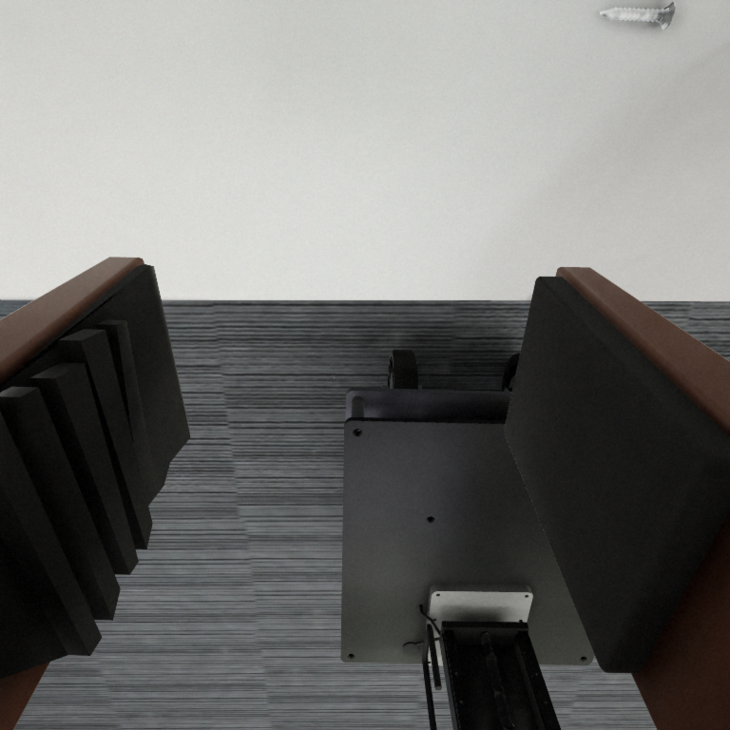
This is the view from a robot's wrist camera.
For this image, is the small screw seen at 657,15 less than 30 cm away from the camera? Yes.
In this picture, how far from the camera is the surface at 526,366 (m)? About 0.065 m.
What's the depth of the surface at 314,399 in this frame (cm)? About 110.8 cm.
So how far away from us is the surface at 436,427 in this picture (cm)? About 68.7 cm.
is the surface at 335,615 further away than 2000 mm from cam No.
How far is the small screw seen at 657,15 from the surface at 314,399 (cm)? About 98.0 cm.
